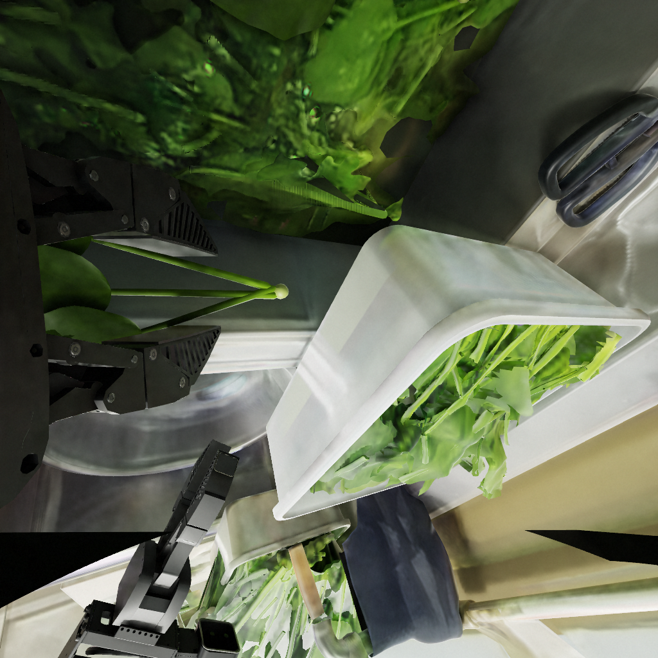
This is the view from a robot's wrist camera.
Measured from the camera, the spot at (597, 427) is 0.306 meters away.
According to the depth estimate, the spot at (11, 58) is 0.185 meters from the camera.
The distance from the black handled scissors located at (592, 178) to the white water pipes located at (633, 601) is 0.331 meters.
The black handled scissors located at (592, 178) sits 0.238 meters from the camera.
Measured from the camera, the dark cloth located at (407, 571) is 0.416 meters away.
